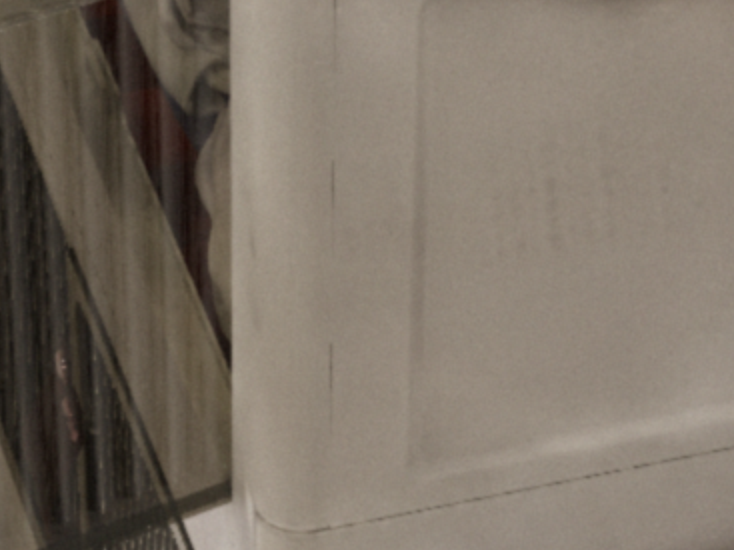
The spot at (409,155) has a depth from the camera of 127 cm.
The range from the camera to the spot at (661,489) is 138 cm.
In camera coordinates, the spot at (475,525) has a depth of 137 cm.
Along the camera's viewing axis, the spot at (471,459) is 135 cm out.
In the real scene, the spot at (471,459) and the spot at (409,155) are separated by 12 cm, point to point.
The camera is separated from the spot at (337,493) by 135 cm.
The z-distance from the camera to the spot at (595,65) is 128 cm.
